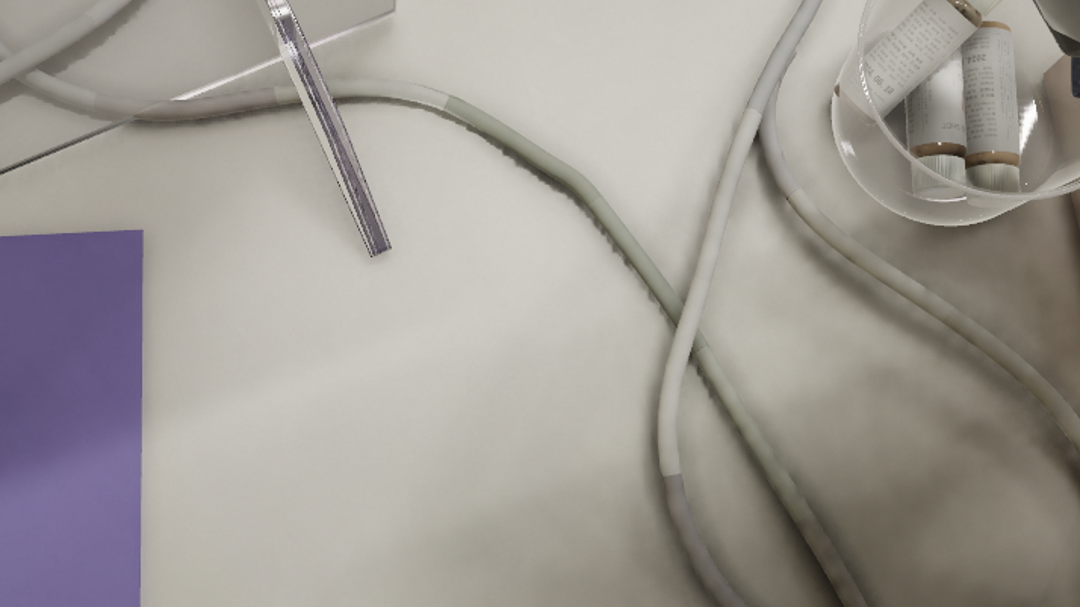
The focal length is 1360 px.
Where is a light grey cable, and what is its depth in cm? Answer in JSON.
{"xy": [822, 541], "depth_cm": 53.1}
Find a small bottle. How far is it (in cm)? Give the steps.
Position in the image: (997, 114)
Opposite edges: (988, 21), (992, 163)
Size in pixels = √((992 - 988)² + (163 - 21)²) = 142 px
Actual size ≈ 6.3 cm
Distance from the camera = focal length × actual size / size in pixels = 1360 × 6.3 / 142 = 60.3 cm
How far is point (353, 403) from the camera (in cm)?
54.7
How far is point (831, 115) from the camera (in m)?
0.594
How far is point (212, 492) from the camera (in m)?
0.535
